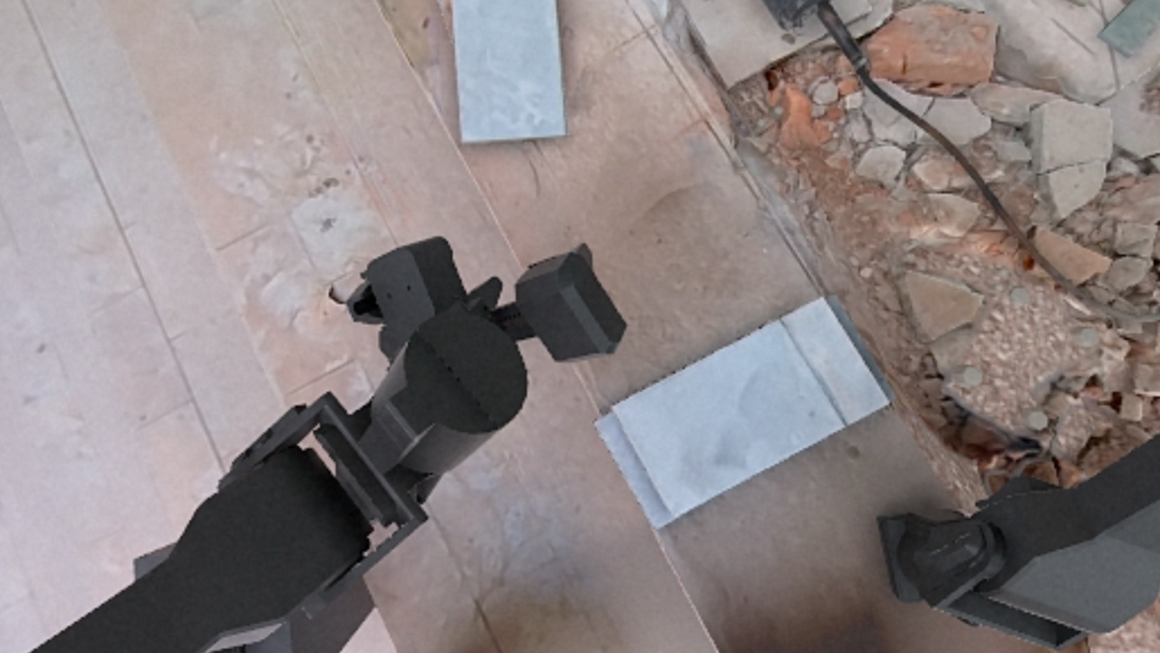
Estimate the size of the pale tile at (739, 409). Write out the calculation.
Physical size: about 19.8 cm
Edges: (642, 461), (855, 349)
Size in pixels = sqrt((855 - 642)^2 + (461 - 349)^2) = 241 px
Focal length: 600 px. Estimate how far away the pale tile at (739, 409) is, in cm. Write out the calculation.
Depth = focal length * physical size / size in pixels = 600 * 19.8 / 241 = 49.3 cm
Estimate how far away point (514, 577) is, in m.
0.663
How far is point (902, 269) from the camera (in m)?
0.582
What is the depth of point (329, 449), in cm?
27.6
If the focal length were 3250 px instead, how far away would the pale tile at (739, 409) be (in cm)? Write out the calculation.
Depth = focal length * physical size / size in pixels = 3250 * 19.8 / 241 = 267.0 cm
